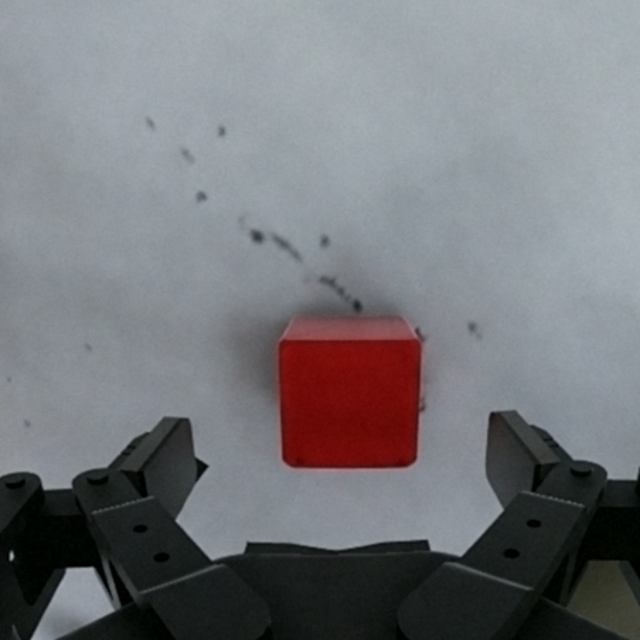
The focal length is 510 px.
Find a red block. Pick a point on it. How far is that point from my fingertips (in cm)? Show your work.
Where the fingertips would meet: at (339, 440), depth ≈ 14.4 cm
Red block: at (346, 363), depth ≈ 16.5 cm
Ahead = object depth − fingertip depth = 16.5 − 14.4 = 2.1 cm
Right of the fingertips ≈ 0.2 cm
Down from the fingertips ≈ -2.0 cm
Distance = √(ahead² + right² + down²) = √(2.1² + 0.2² + (-2.0)²) = 2.9 cm
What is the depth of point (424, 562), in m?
0.070
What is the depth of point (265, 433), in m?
0.219
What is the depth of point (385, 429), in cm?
16.7
